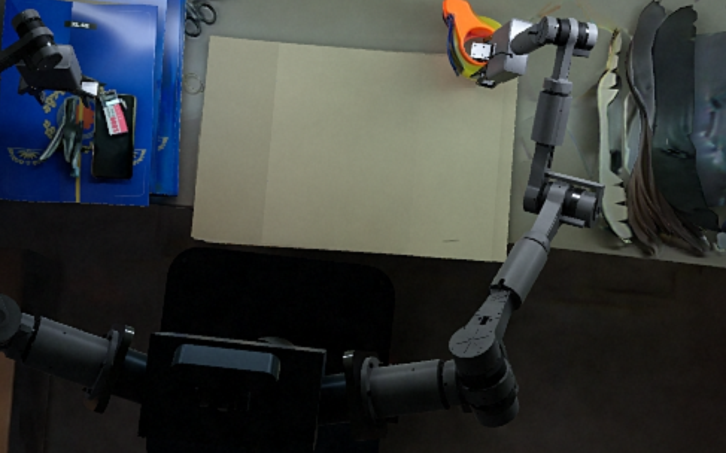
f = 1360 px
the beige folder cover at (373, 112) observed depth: 2.68 metres
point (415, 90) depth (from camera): 2.68 metres
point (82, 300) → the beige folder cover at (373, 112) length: 1.09 metres
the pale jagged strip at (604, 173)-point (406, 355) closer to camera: The pale jagged strip at (604, 173)
